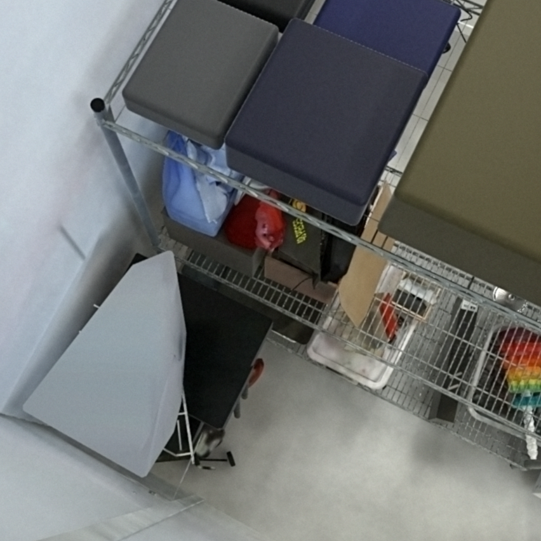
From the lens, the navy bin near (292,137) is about 4.2 feet away.
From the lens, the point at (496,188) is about 3.9 feet away.
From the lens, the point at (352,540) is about 8.9 feet away.
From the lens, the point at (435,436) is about 9.2 feet away.
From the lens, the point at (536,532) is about 9.0 feet away.
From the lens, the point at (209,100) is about 4.4 feet away.
